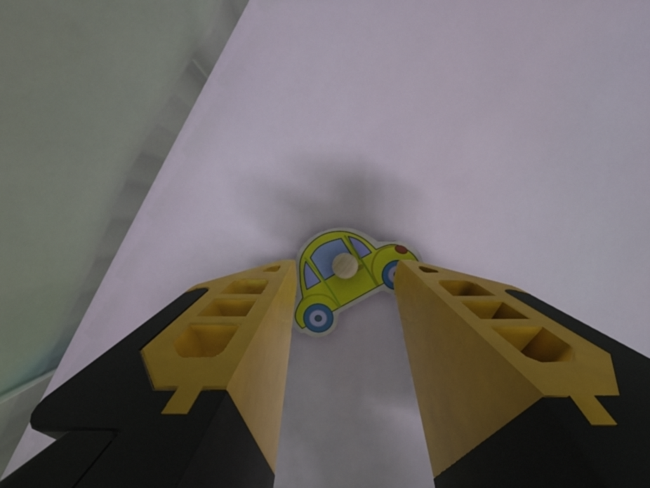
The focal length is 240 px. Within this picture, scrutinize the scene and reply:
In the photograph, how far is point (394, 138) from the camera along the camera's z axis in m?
0.122

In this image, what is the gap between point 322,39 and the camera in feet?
0.389

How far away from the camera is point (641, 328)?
0.424ft

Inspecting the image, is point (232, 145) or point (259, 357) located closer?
point (259, 357)

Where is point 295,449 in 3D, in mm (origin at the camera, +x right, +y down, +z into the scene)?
(-17, 120, 137)

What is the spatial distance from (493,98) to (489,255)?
3.17 inches

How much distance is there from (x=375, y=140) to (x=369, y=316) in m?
0.094

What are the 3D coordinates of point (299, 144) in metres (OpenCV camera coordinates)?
(-0.013, -0.052, 0.123)

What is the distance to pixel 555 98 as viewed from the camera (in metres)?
0.120

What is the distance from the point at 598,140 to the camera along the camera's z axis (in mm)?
121

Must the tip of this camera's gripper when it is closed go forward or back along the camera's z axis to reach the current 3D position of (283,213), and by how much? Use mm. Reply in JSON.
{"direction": "forward", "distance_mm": 30}

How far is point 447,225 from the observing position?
126 millimetres

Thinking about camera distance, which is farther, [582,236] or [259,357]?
[582,236]

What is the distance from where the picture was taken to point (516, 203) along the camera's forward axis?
0.124 meters

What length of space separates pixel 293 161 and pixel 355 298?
0.261ft

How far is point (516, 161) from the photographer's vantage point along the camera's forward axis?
0.402ft

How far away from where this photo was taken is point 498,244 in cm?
12.6

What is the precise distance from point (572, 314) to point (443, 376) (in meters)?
0.125

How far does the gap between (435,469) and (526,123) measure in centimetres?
15.5

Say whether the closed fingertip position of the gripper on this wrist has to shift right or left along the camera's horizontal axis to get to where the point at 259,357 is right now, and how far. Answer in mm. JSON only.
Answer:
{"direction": "left", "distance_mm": 22}

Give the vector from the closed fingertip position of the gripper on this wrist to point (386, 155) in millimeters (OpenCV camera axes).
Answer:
(24, -57, 27)

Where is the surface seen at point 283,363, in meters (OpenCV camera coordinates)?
(-0.014, 0.039, 0.077)

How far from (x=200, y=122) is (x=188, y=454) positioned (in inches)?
5.46

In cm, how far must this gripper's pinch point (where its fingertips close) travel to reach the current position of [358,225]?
3.7

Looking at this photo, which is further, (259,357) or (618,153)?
(618,153)
